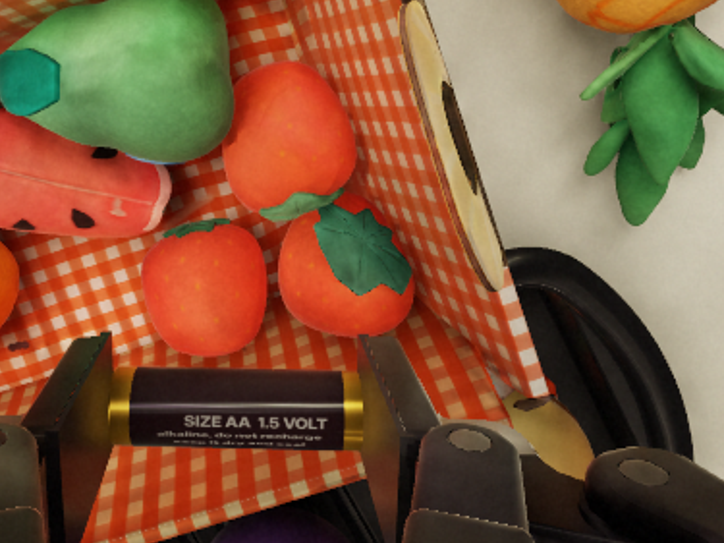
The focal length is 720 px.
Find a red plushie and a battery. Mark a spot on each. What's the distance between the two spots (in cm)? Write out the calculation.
Red plushie: pixel (348, 283), depth: about 24.0 cm
Battery: pixel (215, 412), depth: about 12.9 cm
Gap in the image plane: about 3.8 cm
Depth gap = 24.0 - 12.9 = 11.1 cm
Straight-line distance = sqrt(gap in the image plane^2 + depth gap^2) = sqrt(3.8^2 + 11.1^2) = 11.7 cm
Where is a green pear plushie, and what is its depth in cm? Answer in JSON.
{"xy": [114, 49], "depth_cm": 22.1}
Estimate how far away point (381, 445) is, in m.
0.111
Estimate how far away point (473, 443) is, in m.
0.088
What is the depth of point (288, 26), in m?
0.286
